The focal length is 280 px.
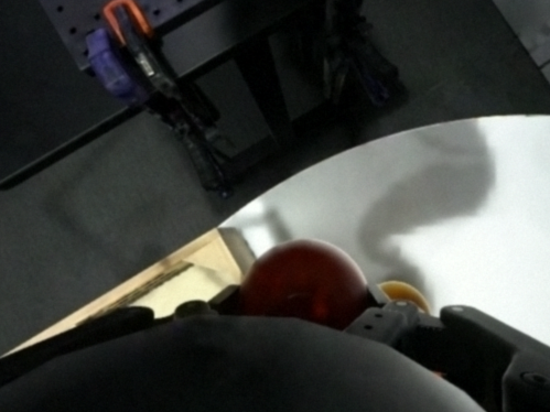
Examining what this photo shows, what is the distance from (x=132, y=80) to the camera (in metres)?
0.248

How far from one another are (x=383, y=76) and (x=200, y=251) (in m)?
0.262

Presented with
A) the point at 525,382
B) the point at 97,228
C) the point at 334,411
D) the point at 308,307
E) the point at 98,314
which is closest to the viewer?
the point at 334,411

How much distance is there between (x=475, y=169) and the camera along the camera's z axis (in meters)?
0.252

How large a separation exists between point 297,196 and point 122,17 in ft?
0.706

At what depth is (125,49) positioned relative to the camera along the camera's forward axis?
29.3cm

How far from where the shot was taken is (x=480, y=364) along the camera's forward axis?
0.086 metres

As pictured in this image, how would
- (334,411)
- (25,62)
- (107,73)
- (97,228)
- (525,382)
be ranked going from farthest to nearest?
1. (97,228)
2. (25,62)
3. (107,73)
4. (525,382)
5. (334,411)

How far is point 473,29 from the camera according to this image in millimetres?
939

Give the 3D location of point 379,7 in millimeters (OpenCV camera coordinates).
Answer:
(417, -761, 1007)

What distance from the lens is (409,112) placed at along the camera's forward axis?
96.6 cm

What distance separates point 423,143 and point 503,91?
1026 millimetres

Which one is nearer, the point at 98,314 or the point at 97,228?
the point at 98,314

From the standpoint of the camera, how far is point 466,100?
0.930m

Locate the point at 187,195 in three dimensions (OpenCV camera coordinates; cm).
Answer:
(-29.4, -4.0, 109.5)

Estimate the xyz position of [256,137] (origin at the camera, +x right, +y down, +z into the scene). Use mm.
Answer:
(-46, -258, 1062)

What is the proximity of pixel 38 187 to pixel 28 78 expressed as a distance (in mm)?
1069

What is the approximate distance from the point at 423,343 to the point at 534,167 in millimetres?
276

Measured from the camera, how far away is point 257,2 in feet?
0.934

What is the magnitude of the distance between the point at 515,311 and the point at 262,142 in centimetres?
81.3

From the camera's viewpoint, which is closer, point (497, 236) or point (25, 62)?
point (497, 236)

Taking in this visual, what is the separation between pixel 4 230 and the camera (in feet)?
3.957

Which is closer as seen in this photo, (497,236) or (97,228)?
(497,236)
